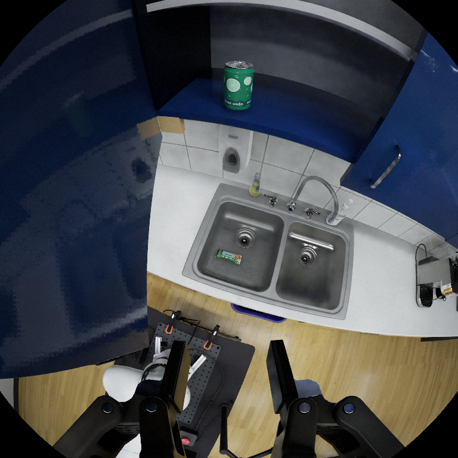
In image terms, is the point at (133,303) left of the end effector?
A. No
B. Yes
B
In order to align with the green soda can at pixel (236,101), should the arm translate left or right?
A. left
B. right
B
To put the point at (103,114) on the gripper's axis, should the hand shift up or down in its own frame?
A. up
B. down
A
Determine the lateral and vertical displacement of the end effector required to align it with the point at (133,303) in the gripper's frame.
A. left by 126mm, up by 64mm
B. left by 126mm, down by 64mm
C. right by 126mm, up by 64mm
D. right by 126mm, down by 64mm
B
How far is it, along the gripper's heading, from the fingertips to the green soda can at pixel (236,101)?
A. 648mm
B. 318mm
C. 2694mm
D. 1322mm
B
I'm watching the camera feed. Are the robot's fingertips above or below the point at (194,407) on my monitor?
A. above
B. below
A
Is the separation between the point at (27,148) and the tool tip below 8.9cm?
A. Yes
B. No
B
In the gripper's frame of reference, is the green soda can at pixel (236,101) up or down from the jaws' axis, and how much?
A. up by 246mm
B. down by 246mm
A
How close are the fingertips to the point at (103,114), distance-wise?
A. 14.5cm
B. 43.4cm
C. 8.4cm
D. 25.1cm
D
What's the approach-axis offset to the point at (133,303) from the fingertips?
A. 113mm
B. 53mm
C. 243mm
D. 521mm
A
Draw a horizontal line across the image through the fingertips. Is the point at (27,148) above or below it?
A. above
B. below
A
